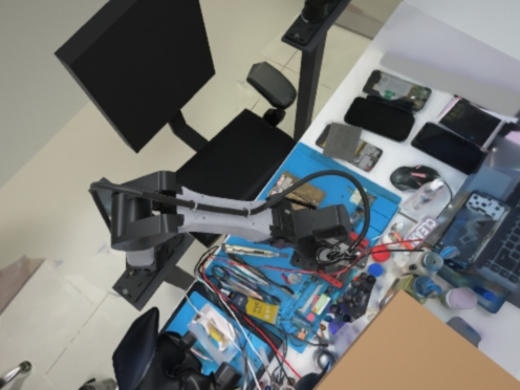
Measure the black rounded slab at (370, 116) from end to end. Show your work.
Actual span ~ 16.0 cm
Edges: (348, 109), (410, 129)
Span in the image = sqrt((410 - 348)**2 + (129 - 109)**2) = 65 px
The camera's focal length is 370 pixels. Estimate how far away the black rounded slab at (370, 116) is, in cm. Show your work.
Depth = focal length * actual span / span in the image = 370 * 16.0 / 65 = 91.1 cm
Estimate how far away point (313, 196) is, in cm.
92.3
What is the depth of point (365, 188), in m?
0.911
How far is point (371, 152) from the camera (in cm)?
92.9
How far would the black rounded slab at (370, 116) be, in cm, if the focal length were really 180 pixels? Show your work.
Depth = focal length * actual span / span in the image = 180 * 16.0 / 65 = 44.3 cm
